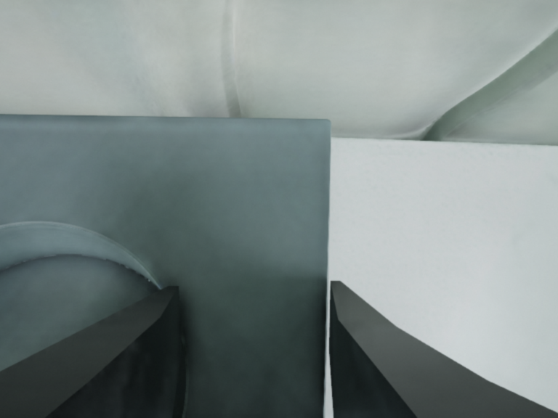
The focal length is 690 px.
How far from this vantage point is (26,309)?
0.391ft

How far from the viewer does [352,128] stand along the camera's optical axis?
254 mm

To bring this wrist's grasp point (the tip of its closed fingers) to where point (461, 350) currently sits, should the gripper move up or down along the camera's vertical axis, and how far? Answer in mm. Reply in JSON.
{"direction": "down", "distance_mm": 29}

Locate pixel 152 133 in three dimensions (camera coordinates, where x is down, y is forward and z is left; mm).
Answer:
(-12, 114, 21)

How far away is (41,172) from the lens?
0.112 m

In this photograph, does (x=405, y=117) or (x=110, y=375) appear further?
(x=405, y=117)

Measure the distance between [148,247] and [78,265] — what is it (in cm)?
2.2

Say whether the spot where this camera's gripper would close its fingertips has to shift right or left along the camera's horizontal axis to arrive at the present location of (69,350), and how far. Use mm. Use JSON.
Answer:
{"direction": "left", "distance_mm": 18}

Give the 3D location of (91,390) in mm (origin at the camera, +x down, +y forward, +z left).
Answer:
(17, 65, 17)

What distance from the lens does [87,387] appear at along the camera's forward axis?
0.064 m

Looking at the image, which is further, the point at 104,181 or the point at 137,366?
the point at 104,181

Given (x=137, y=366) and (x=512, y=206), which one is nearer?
(x=137, y=366)

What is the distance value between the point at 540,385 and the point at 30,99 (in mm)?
198

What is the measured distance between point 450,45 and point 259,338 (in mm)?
136

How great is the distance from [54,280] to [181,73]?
0.388 feet

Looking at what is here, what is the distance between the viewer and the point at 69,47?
0.214 m

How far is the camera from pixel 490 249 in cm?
24.1

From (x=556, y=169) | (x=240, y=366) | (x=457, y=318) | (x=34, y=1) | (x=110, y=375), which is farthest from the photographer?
(x=556, y=169)

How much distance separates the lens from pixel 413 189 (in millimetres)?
250

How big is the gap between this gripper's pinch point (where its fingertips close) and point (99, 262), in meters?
0.036

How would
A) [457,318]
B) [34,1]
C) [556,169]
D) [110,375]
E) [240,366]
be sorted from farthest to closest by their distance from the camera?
[556,169] → [457,318] → [34,1] → [240,366] → [110,375]

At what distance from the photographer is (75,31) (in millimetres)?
206

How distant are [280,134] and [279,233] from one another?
0.017 m

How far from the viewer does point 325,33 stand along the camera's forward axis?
202mm

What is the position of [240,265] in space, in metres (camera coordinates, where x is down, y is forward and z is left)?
(0.009, 0.104, 0.006)

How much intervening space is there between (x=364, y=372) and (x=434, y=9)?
14.2 centimetres

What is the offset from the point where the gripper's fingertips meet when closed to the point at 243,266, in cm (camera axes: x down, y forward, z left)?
(-0.9, 0.3, 0.1)
